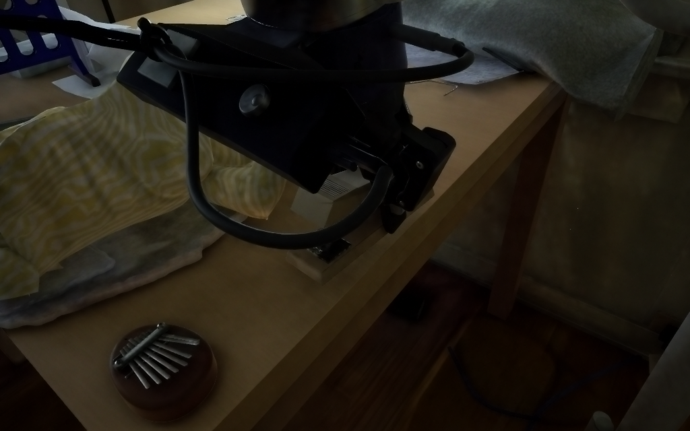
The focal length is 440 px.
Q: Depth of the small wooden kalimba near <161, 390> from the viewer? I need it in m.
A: 0.261 m or so.
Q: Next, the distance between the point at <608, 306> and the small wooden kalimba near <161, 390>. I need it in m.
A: Around 1.140 m.
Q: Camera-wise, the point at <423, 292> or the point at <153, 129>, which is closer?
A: I'd say the point at <153, 129>.
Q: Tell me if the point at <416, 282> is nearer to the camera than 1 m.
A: no
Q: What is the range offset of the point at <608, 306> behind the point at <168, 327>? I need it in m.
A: 0.810 m.
